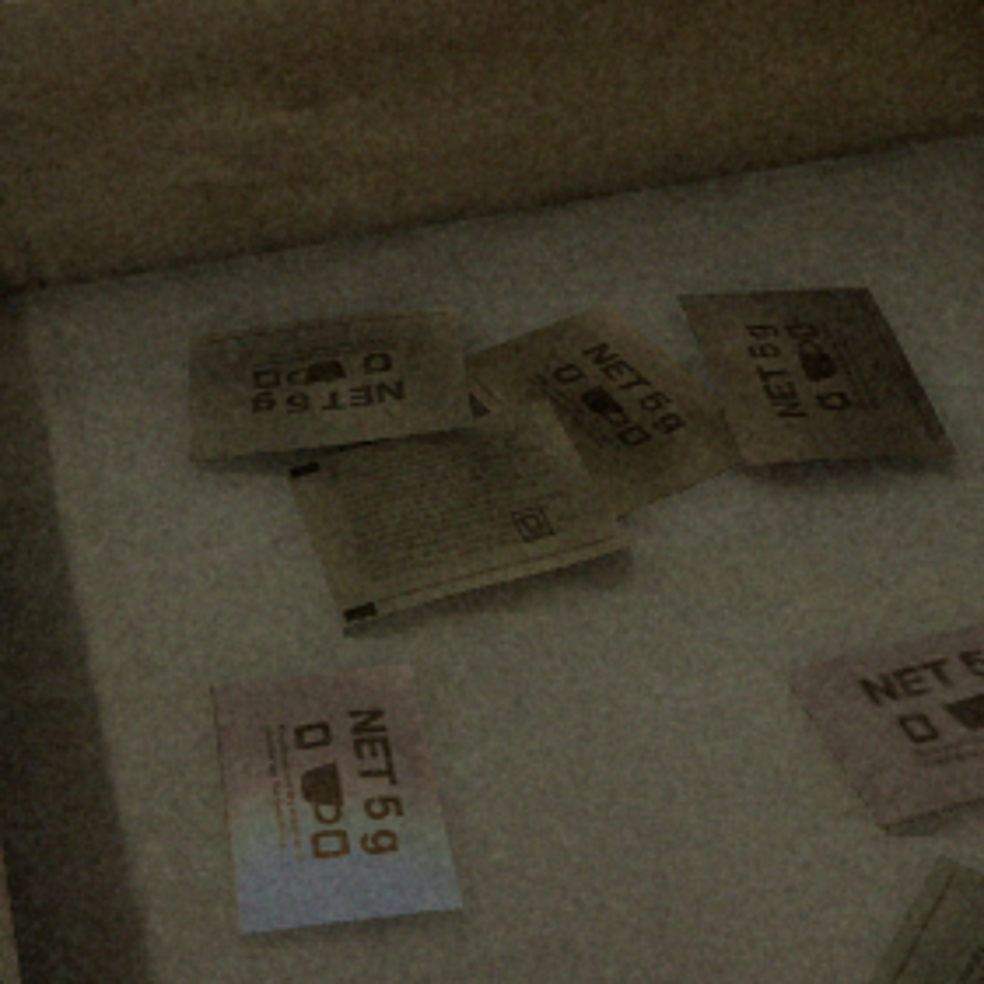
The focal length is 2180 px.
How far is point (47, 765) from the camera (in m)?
0.41
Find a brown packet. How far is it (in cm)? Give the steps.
Location: (397, 383)
Edges: (189, 398), (465, 364)
Size in the image = sqrt((465 - 189)^2 + (398 - 364)^2) = 278 px
Physical size ≈ 6.3 cm
Depth = focal length * physical size / size in the image = 2180 * 6.3 / 278 = 49.4 cm
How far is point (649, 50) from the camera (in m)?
0.53
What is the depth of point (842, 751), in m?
0.40
